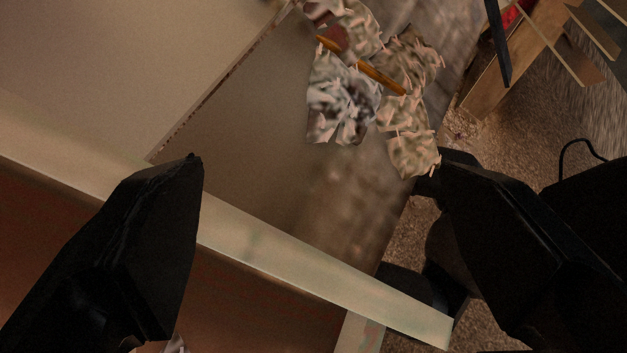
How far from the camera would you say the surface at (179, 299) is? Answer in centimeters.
Approximately 7.6 cm.
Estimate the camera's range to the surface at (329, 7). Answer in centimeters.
About 25.6 cm.
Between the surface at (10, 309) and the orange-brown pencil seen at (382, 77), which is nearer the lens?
The surface at (10, 309).
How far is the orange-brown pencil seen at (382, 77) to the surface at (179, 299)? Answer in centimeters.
25.4 cm
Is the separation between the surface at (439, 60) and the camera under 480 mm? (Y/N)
Y
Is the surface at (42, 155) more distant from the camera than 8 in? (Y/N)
N
